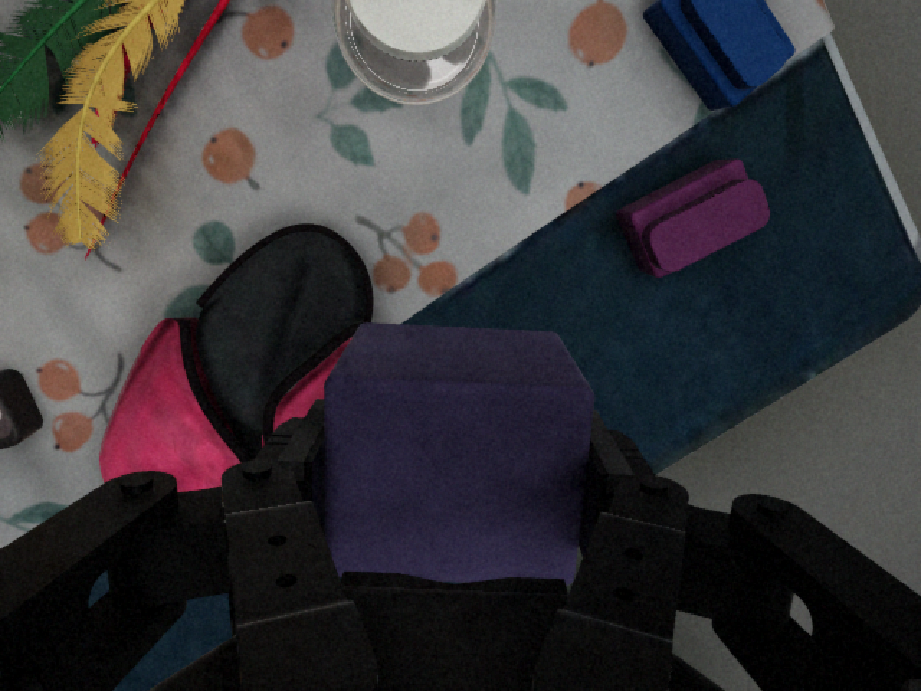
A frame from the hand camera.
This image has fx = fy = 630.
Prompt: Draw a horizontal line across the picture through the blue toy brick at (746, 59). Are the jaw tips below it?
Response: Yes

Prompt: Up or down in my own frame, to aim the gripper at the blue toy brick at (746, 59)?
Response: Up

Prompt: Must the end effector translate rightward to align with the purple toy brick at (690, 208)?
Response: Yes

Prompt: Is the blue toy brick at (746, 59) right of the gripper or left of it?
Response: Right

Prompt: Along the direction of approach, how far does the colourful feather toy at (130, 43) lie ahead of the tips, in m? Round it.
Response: 0.13 meters

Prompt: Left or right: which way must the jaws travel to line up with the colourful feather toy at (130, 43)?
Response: Left

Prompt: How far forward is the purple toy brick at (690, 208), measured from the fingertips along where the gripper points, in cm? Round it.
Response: 16 centimeters

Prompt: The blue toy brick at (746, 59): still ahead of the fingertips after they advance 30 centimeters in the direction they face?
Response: No

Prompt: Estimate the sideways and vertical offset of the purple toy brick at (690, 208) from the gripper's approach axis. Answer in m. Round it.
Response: 0.11 meters to the right, 0.05 meters up

